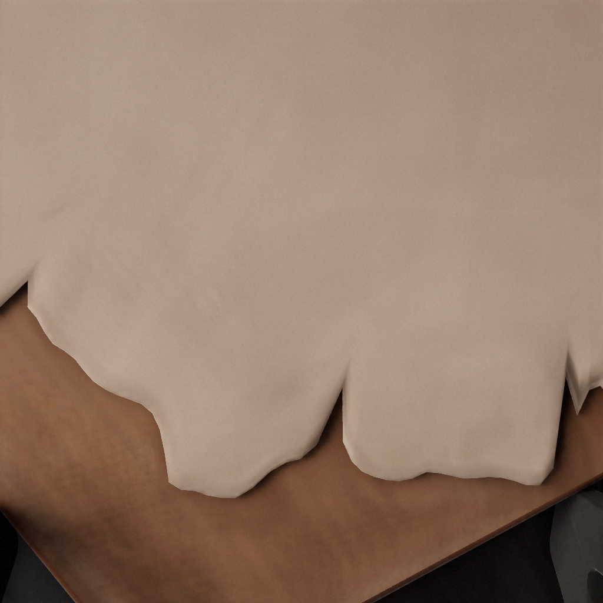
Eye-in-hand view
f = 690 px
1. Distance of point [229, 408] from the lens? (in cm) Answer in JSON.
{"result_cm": 9.9}
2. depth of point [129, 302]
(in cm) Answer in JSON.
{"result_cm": 9.5}
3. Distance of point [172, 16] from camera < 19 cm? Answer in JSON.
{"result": true}
